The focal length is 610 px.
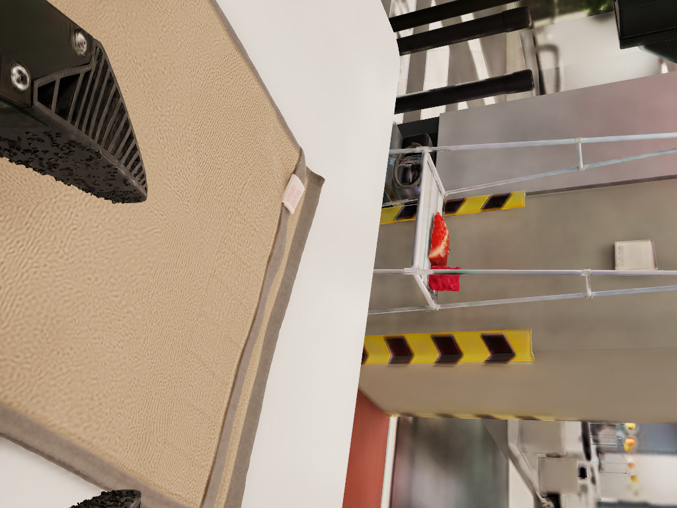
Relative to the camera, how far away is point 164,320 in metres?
0.372

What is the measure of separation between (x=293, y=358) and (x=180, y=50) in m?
0.267

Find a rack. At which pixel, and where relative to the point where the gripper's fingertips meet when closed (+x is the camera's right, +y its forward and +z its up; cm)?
(422, 254), offset (35.7, 195.4, 2.5)

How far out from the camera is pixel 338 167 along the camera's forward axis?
659mm

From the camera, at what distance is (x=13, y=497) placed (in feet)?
0.920

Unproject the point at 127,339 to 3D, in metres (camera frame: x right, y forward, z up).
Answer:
(-0.119, 0.343, -0.048)

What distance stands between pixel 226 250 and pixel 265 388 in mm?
116

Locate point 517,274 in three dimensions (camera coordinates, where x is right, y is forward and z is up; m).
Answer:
(0.573, 1.941, -0.064)

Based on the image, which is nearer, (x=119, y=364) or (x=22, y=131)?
(x=22, y=131)

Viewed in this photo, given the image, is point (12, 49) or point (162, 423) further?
point (162, 423)

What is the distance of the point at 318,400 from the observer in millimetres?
569

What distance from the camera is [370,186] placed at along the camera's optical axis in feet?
2.437

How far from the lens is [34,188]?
295 mm

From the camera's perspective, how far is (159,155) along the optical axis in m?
0.379

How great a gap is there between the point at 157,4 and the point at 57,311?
0.690 feet

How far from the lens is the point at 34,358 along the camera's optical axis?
0.284 meters

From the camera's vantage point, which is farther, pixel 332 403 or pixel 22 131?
pixel 332 403

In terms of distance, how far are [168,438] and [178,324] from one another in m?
0.069
